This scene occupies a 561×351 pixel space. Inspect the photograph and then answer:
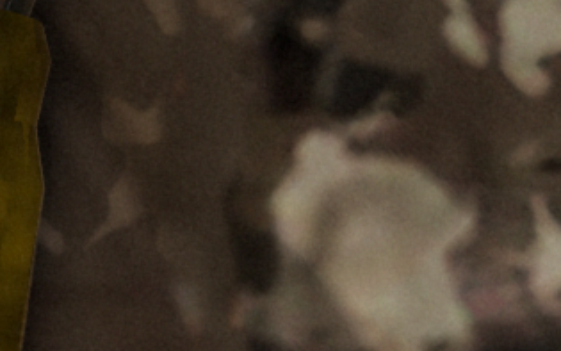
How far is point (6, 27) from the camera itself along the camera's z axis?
18.8cm

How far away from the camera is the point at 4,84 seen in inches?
7.34

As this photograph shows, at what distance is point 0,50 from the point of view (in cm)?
18.6

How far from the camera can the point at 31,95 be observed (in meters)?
0.190

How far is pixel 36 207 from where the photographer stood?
188 mm

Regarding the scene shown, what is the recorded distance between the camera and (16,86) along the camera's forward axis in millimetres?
188

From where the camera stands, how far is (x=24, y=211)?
186 millimetres

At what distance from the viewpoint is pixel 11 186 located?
184mm
